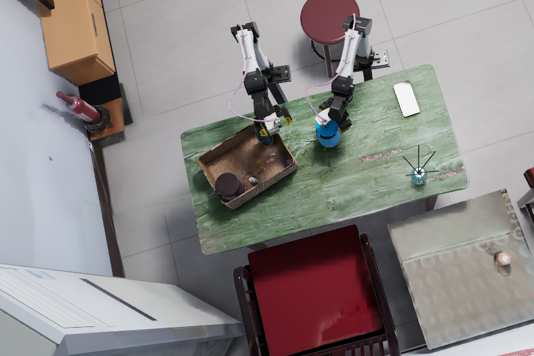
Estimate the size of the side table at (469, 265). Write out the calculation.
Physical size ≈ 56.9 cm
Edge pixels: (449, 205), (491, 331)
Size in the image = √((491 − 449)² + (331 − 205)²) = 133 px
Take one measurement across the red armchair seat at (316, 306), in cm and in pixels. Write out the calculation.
Physical size ≈ 50.3 cm
Edge pixels: (299, 239), (327, 344)
Size in the image = √((327 − 299)² + (344 − 239)²) = 109 px
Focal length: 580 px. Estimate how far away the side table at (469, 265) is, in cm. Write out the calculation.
Distance from the camera = focal length × physical size / size in the image = 580 × 56.9 / 133 = 248.1 cm
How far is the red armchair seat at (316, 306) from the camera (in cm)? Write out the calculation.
Distance from the camera = focal length × physical size / size in the image = 580 × 50.3 / 109 = 267.7 cm
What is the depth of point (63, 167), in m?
3.063
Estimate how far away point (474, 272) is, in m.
2.539
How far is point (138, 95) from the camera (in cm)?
361.0
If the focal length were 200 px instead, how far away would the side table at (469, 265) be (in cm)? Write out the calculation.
Distance from the camera = focal length × physical size / size in the image = 200 × 56.9 / 133 = 85.6 cm
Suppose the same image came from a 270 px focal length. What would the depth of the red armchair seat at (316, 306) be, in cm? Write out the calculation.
Distance from the camera = focal length × physical size / size in the image = 270 × 50.3 / 109 = 124.6 cm
